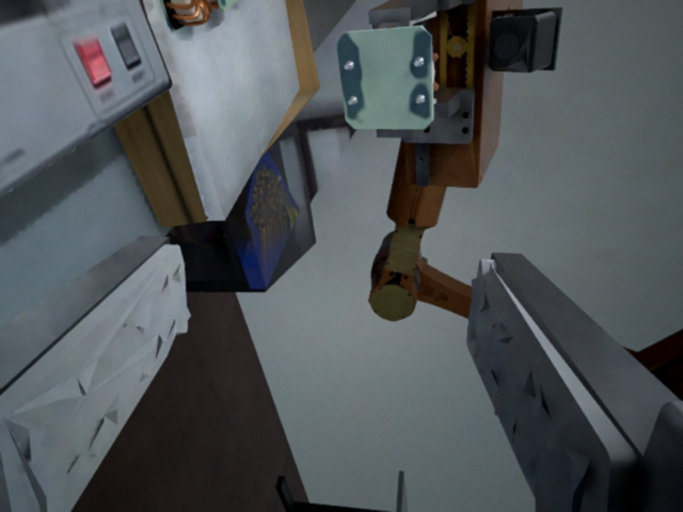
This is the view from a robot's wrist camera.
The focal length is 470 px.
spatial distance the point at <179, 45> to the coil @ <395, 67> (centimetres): 17.2
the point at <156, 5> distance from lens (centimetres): 25.9
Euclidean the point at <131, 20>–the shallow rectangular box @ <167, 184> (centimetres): 11.5
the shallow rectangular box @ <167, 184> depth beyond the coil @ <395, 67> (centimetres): 15.1
